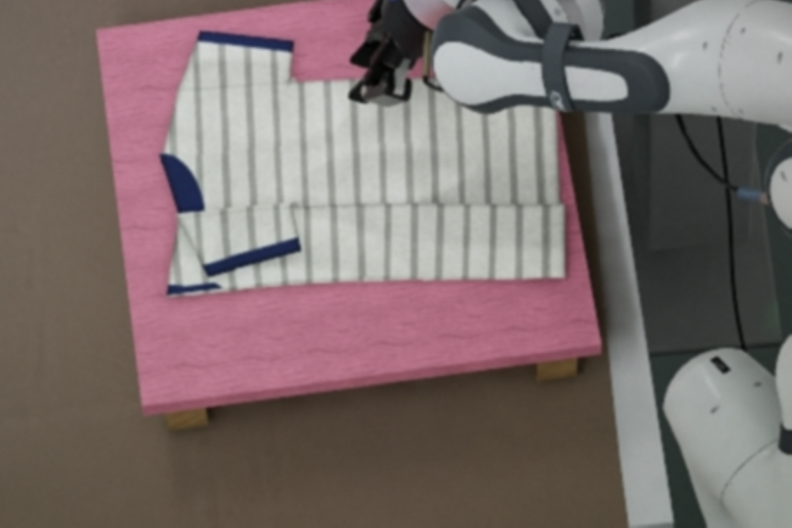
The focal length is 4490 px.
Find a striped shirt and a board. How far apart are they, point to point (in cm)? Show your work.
Striped shirt: at (275, 147), depth ~ 447.9 cm
Board: at (497, 320), depth ~ 437.2 cm
Offset in the image plane ~ 27.4 cm
Depth offset = 447.9 - 437.2 = 10.7 cm
Total distance = sqrt(offset in the image plane**2 + depth offset**2) = sqrt(27.4**2 + 10.7**2) = 29.4 cm
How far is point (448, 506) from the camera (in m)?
4.383
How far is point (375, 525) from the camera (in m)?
4.377
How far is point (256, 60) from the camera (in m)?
4.532
